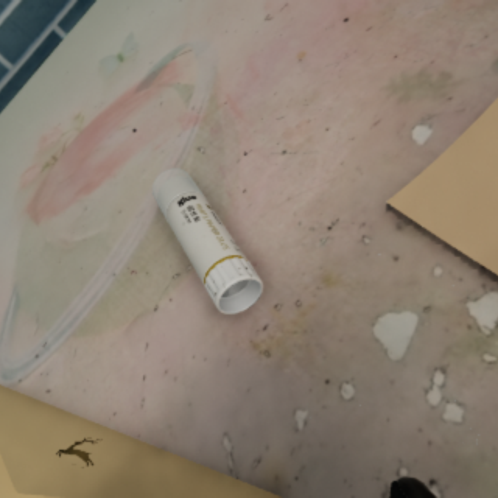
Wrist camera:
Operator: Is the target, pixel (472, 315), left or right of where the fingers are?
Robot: Right, judging by the image.
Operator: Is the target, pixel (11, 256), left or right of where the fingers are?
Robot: Left, judging by the image.
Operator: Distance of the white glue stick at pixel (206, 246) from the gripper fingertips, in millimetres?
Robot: Around 172 mm, I'd say.
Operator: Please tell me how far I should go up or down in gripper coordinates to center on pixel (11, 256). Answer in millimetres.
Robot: For the arm to point straight at pixel (11, 256), its up/down shift in the gripper's own frame is 97 mm down.
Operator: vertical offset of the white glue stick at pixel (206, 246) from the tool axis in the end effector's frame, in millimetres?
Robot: Shift 29 mm down.
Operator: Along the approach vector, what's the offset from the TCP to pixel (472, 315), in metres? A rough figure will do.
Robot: 0.10 m along the approach axis.
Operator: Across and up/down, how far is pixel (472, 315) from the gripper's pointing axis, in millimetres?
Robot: Move the gripper 102 mm right and 28 mm down.
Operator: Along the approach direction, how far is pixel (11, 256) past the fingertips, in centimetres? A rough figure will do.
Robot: 30 cm from the fingertips.
